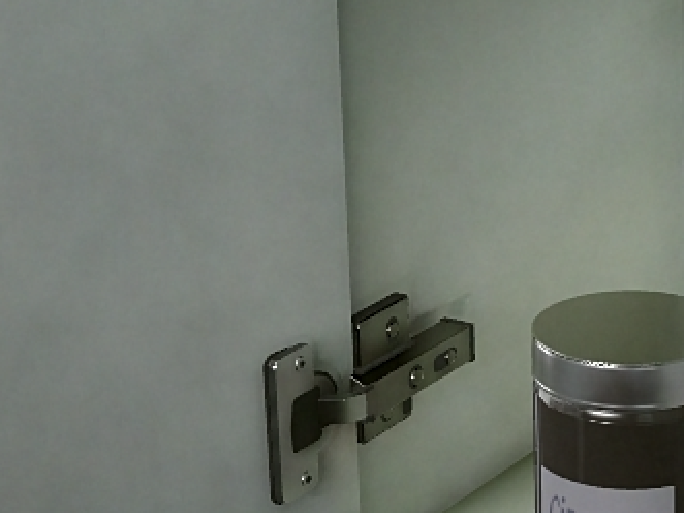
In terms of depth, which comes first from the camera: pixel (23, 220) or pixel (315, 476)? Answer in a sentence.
Measured from the camera, the closer of pixel (23, 220) and pixel (315, 476) is pixel (23, 220).
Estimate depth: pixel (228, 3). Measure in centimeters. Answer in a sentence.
The estimated depth of pixel (228, 3) from the camera is 96.0 cm.
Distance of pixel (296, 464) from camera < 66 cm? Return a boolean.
False
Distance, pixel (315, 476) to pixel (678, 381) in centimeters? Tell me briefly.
Straight-line distance, pixel (315, 476) to pixel (678, 381): 15.3 cm.
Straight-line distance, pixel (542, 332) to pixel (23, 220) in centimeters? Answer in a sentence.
Pixel (542, 332) and pixel (23, 220) are 22.7 cm apart.
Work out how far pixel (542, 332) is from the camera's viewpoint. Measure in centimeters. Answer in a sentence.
Relative to the camera, pixel (542, 332) sits at a depth of 102.9 cm.
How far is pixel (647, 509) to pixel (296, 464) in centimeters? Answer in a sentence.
The actual distance between pixel (647, 509) and pixel (296, 464) is close to 13.9 cm.
